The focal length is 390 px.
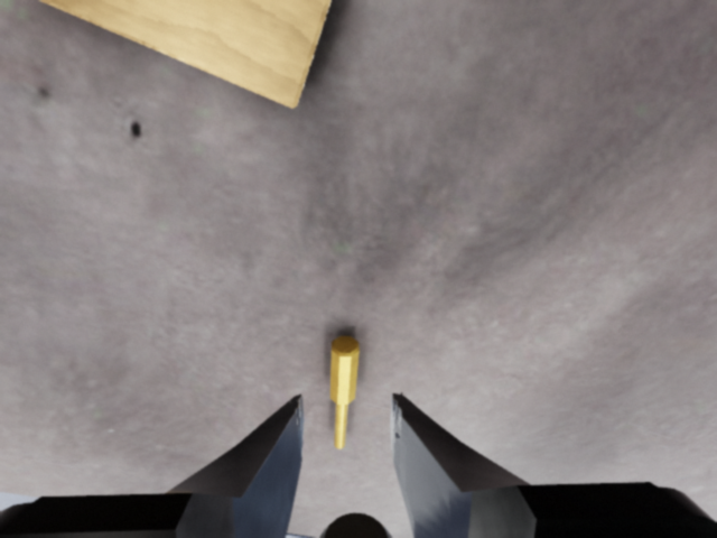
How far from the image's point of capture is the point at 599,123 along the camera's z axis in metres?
0.120

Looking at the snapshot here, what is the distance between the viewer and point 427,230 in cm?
13.9

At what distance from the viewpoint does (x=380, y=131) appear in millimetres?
118

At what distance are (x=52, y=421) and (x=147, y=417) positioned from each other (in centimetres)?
4.7

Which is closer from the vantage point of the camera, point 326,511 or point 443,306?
point 443,306

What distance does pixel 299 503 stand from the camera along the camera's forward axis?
0.842 ft

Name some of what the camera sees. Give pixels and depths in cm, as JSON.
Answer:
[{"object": "pin", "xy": [338, 390], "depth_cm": 17.1}]

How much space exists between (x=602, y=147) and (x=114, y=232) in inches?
6.48

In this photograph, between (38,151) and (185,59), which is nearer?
(185,59)

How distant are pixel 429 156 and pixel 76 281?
13.7 cm

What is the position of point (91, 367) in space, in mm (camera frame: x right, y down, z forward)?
(-119, 44, 174)

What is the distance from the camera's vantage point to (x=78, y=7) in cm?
8.4

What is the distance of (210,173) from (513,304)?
12.6 cm

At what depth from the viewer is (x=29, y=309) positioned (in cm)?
15.4

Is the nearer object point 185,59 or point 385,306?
point 185,59

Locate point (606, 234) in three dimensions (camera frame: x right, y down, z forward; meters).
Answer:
(0.091, -0.013, 0.143)

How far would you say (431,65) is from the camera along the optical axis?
0.108 metres

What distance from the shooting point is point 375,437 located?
8.46 inches
